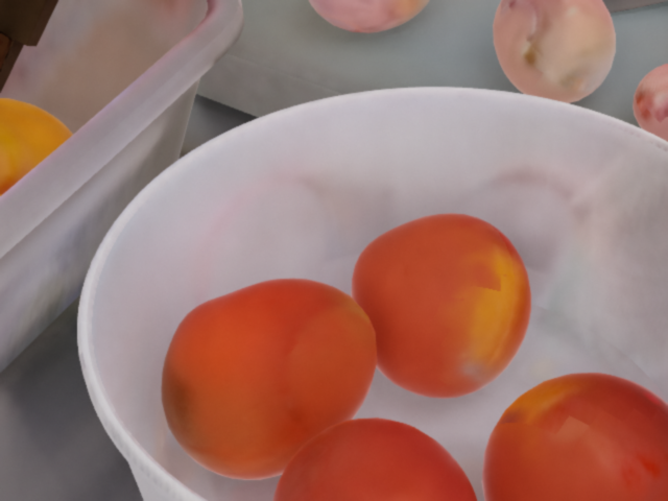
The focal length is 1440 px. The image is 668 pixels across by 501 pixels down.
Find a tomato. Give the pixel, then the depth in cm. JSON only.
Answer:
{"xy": [467, 283], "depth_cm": 41.6}

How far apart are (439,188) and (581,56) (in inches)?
3.13

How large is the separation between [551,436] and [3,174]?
19.6cm

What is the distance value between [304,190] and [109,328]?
0.093 meters

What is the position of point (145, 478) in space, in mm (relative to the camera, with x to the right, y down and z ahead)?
(-44, 53, 333)

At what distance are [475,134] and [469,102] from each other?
0.011 meters

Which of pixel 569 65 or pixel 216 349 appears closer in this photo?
pixel 216 349

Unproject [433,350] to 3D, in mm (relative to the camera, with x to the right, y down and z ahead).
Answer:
(29, 29, 417)

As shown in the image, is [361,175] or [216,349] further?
[361,175]

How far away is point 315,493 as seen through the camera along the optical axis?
0.353 meters

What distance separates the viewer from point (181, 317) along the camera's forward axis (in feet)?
1.427

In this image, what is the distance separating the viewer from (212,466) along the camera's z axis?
403 millimetres

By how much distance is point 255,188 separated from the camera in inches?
17.48

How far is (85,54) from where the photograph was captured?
0.518 meters

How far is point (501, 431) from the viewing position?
379mm

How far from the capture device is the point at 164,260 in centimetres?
42.2

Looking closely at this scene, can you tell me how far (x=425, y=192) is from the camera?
1.521ft
